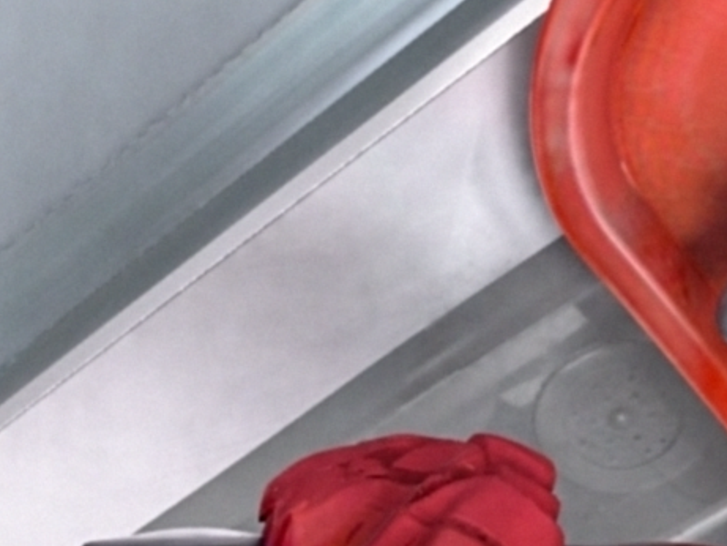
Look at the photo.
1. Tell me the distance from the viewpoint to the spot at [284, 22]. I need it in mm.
approximately 181 mm
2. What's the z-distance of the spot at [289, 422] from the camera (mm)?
approximately 244 mm
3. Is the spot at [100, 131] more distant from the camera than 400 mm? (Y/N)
N
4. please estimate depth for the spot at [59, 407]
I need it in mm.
approximately 251 mm
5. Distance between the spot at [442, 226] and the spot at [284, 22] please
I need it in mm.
approximately 62 mm
